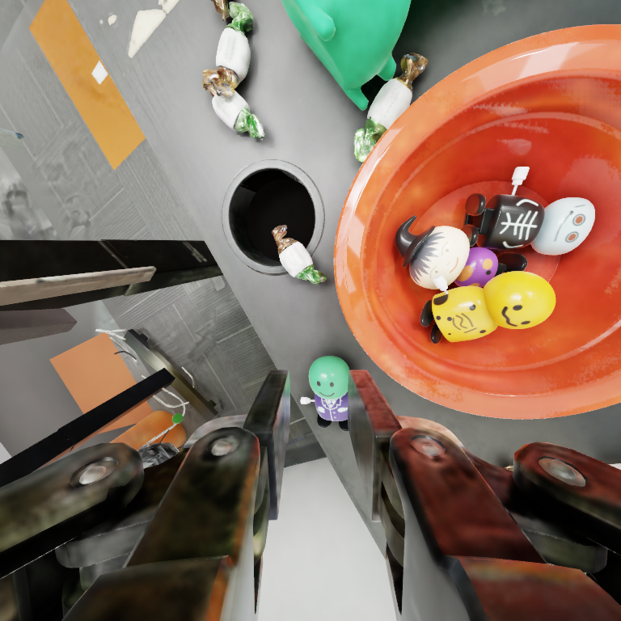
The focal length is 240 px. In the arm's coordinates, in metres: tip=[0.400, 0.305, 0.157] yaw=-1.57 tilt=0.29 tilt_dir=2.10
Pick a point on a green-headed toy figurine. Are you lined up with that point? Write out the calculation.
Green-headed toy figurine: pixel (327, 373)
Going straight down, the gripper lands at: (350, 312)
Gap right in the image: about -0.013 m
Gap up in the image: about -0.040 m
Image right, in the arm's axes = (cos(yaw), sin(yaw)) = (cos(-1.57), sin(-1.57)) = (0.001, -1.000)
Image up, in the arm's axes = (-sin(yaw), cos(yaw)) = (1.000, 0.001)
Move = gap right * image right + gap up * image up = -0.013 * (0.001, -1.000) + (-0.040) * (1.000, 0.001) = (-0.040, 0.013) m
Goal = tip + move = (0.400, 0.305) + (-0.040, 0.013) = (0.360, 0.318) m
Length of the move = sqrt((-0.040)^2 + 0.013^2) = 0.042 m
Lined up (within 0.02 m)? 0.042 >= 0.02, so no
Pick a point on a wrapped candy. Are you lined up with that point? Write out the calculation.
Wrapped candy: pixel (236, 66)
Going straight down, the gripper lands at: (350, 312)
Gap right in the image: about -0.079 m
Gap up in the image: about 0.165 m
Image right, in the arm's axes = (cos(yaw), sin(yaw)) = (cos(-1.57), sin(-1.57)) = (0.001, -1.000)
Image up, in the arm's axes = (-sin(yaw), cos(yaw)) = (1.000, 0.001)
Move = gap right * image right + gap up * image up = -0.079 * (0.001, -1.000) + 0.165 * (1.000, 0.001) = (0.165, 0.079) m
Goal = tip + move = (0.400, 0.305) + (0.165, 0.079) = (0.565, 0.384) m
Length of the move = sqrt(0.165^2 + 0.079^2) = 0.183 m
Lined up (within 0.02 m)? 0.183 >= 0.02, so no
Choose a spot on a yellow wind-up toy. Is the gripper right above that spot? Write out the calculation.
Yellow wind-up toy: pixel (500, 306)
Going straight down, the gripper lands at: (350, 312)
Gap right in the image: about 0.080 m
Gap up in the image: about 0.023 m
Image right, in the arm's axes = (cos(yaw), sin(yaw)) = (cos(-1.57), sin(-1.57)) = (0.001, -1.000)
Image up, in the arm's axes = (-sin(yaw), cos(yaw)) = (1.000, 0.001)
Move = gap right * image right + gap up * image up = 0.080 * (0.001, -1.000) + 0.023 * (1.000, 0.001) = (0.023, -0.080) m
Goal = tip + move = (0.400, 0.305) + (0.023, -0.080) = (0.423, 0.225) m
Length of the move = sqrt(0.023^2 + (-0.080)^2) = 0.083 m
Lined up (within 0.02 m)? 0.083 >= 0.02, so no
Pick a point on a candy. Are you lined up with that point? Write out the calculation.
Candy: pixel (243, 122)
Going straight down, the gripper lands at: (350, 312)
Gap right in the image: about -0.079 m
Gap up in the image: about 0.135 m
Image right, in the arm's axes = (cos(yaw), sin(yaw)) = (cos(-1.57), sin(-1.57)) = (0.001, -1.000)
Image up, in the arm's axes = (-sin(yaw), cos(yaw)) = (1.000, 0.001)
Move = gap right * image right + gap up * image up = -0.079 * (0.001, -1.000) + 0.135 * (1.000, 0.001) = (0.135, 0.079) m
Goal = tip + move = (0.400, 0.305) + (0.135, 0.079) = (0.535, 0.384) m
Length of the move = sqrt(0.135^2 + 0.079^2) = 0.156 m
Lined up (within 0.02 m)? 0.156 >= 0.02, so no
